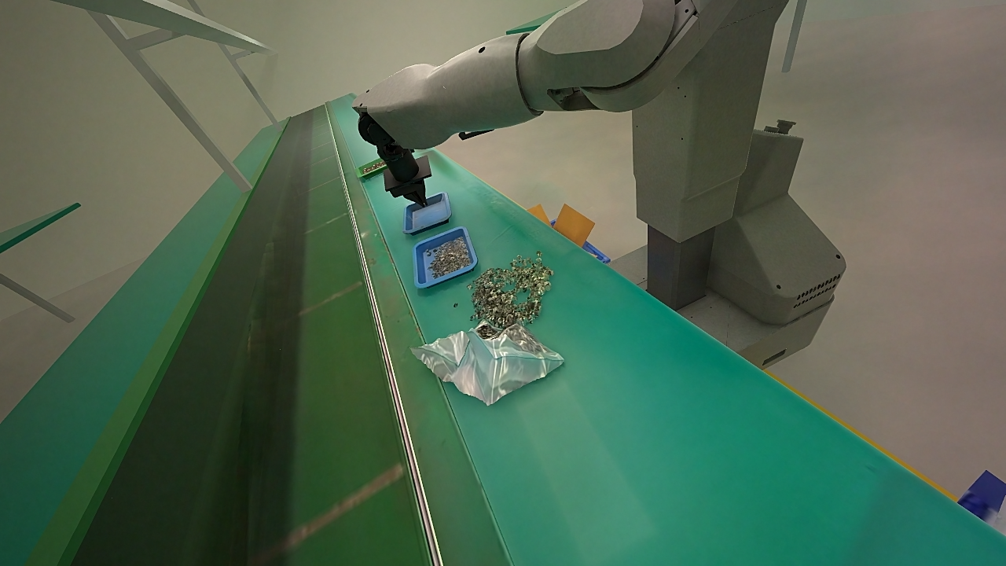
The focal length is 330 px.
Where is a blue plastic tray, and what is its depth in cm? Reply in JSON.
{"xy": [421, 271], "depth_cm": 60.8}
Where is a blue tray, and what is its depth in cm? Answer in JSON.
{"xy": [429, 220], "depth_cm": 77.6}
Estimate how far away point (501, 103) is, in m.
0.423
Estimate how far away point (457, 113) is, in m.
0.462
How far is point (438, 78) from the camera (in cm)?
45.6
